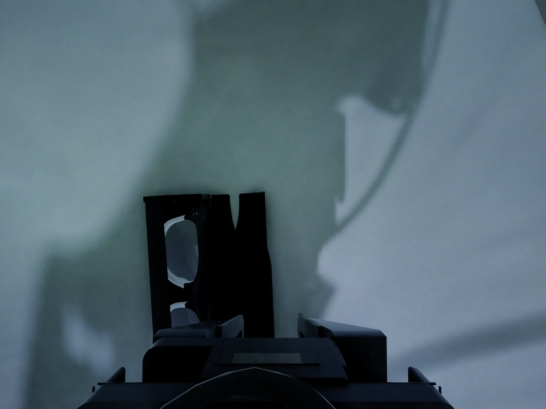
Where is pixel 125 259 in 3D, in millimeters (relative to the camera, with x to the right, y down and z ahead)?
(-134, 50, 197)

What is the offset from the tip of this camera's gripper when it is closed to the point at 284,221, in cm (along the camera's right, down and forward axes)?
(1.1, -7.1, 3.5)

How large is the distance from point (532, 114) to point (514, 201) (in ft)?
0.24

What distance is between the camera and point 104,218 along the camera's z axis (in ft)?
0.64

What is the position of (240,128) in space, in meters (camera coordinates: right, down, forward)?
(-0.028, -0.065, 0.186)

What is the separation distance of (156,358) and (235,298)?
11.8 cm

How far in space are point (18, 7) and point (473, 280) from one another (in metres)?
0.46

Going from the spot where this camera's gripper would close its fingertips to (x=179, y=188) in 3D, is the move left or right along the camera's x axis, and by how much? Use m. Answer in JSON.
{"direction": "left", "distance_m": 0.081}

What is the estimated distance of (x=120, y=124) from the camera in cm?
18.9

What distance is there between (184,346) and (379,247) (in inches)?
6.44

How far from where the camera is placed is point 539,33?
178mm

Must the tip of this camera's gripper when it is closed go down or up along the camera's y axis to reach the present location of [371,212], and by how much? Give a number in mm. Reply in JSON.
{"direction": "up", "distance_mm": 79}

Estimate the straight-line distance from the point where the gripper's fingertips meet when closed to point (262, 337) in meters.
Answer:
0.03

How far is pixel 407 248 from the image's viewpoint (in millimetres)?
185

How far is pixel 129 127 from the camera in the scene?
0.19 metres

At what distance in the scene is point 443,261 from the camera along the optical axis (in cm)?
18.6

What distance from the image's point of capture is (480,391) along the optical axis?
0.18 meters

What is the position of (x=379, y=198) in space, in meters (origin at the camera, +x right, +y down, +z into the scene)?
(0.090, -0.005, 0.183)

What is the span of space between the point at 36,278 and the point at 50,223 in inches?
2.10

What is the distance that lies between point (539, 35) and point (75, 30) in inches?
15.41

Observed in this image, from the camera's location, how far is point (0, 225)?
7.78 inches

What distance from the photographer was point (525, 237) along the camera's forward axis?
7.19 inches
